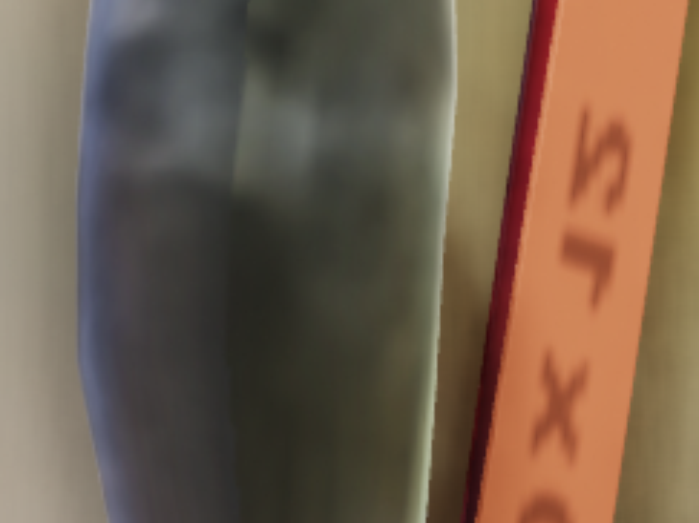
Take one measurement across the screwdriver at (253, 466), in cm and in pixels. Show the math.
Physical size: about 2.8 cm
Endpoints: (94, 461), (428, 473)
Size in pixels = sqrt((428 - 94)^2 + (473 - 461)^2) = 334 px
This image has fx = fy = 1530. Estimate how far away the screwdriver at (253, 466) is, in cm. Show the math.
Depth = focal length * physical size / size in pixels = 1530 * 2.8 / 334 = 12.8 cm
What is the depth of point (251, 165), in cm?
12.0
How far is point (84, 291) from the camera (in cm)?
12.7
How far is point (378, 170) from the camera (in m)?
0.124
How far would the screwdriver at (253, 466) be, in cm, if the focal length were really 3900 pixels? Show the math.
Depth = focal length * physical size / size in pixels = 3900 * 2.8 / 334 = 32.7 cm
